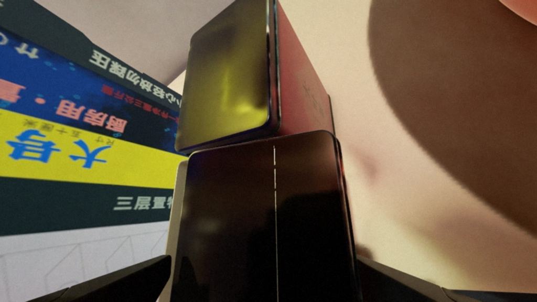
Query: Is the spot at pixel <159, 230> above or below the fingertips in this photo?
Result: above
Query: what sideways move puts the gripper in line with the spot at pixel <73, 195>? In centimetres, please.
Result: left 19 centimetres
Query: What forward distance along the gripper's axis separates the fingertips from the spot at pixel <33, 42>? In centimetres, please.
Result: about 7 centimetres
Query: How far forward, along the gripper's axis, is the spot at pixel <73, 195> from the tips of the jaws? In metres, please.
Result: about 0.09 metres
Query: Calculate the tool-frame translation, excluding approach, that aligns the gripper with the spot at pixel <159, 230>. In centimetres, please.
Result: left 15 centimetres and down 4 centimetres
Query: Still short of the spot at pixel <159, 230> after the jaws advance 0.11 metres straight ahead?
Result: yes
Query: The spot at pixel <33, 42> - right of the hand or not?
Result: no
